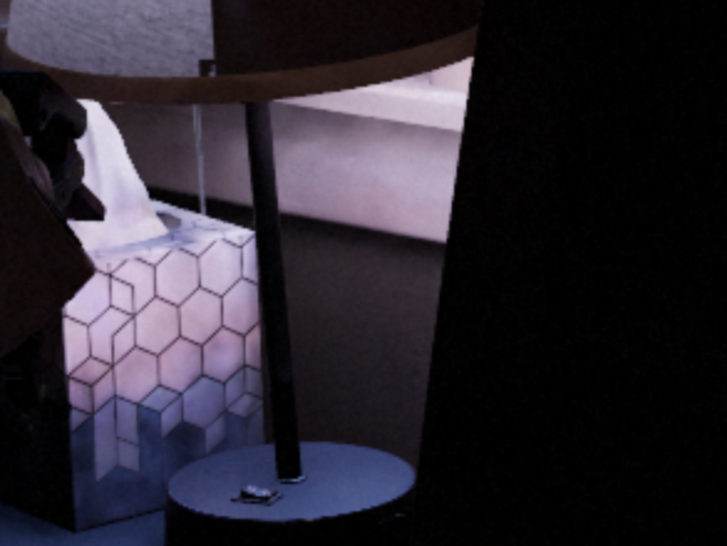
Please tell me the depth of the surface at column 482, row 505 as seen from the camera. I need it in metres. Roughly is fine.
1.4 m
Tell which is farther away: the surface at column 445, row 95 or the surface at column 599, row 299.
the surface at column 445, row 95
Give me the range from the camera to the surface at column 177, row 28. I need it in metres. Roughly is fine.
1.6 m
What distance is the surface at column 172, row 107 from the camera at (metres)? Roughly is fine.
2.0 m
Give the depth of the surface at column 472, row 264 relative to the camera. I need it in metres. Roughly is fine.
1.4 m
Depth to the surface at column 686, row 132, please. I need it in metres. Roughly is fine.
1.4 m
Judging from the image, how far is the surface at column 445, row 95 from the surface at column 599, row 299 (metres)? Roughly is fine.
0.4 m
